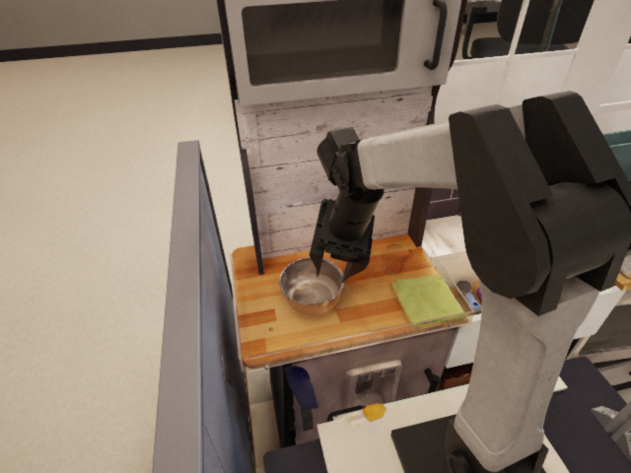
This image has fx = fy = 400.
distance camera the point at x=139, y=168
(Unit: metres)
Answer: ~2.178 m
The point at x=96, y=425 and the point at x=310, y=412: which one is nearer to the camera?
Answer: The point at x=310, y=412
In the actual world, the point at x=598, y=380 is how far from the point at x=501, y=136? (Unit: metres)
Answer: ~0.563 m
